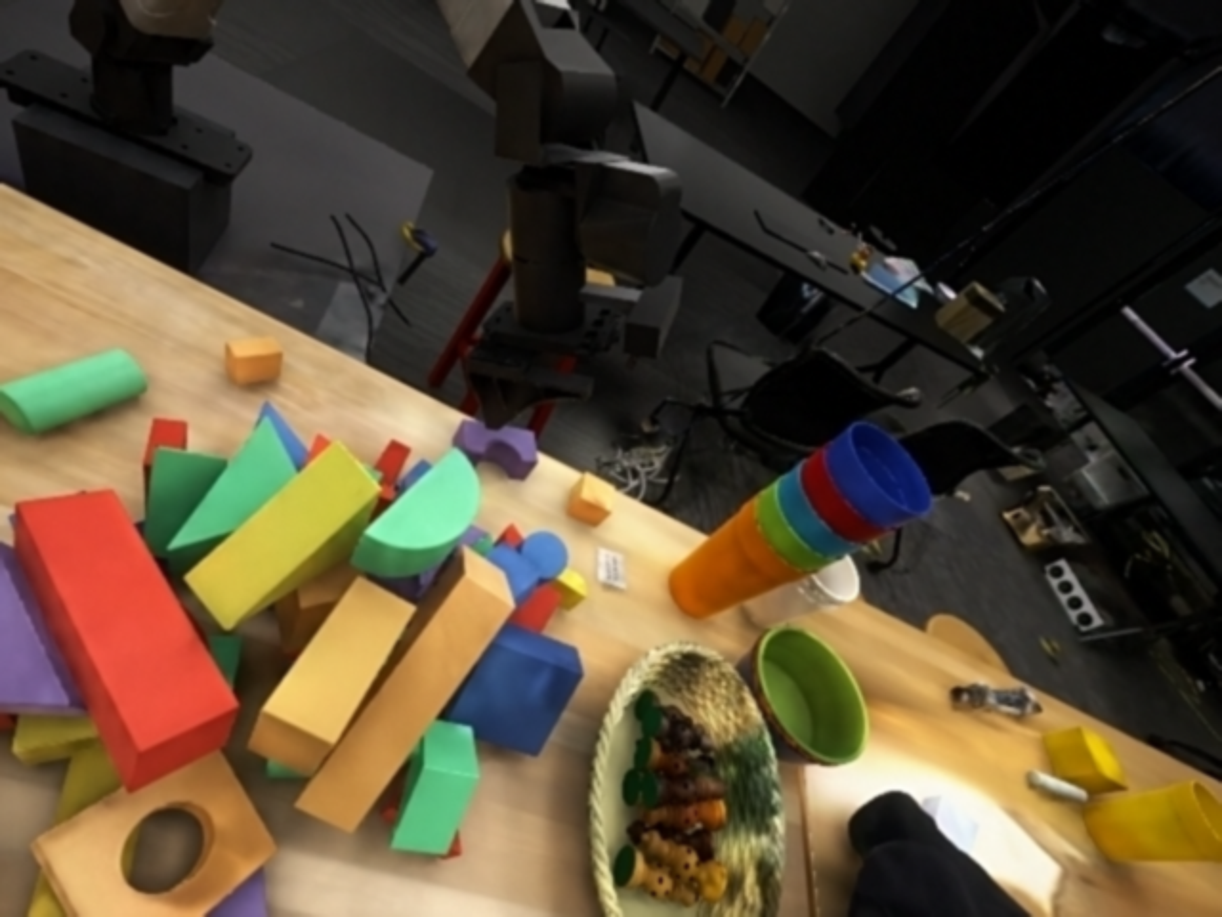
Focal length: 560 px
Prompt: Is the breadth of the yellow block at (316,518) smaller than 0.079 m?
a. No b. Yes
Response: b

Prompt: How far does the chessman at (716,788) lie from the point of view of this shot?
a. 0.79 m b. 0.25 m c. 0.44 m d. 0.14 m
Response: c

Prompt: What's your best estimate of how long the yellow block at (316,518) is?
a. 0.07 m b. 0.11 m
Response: b

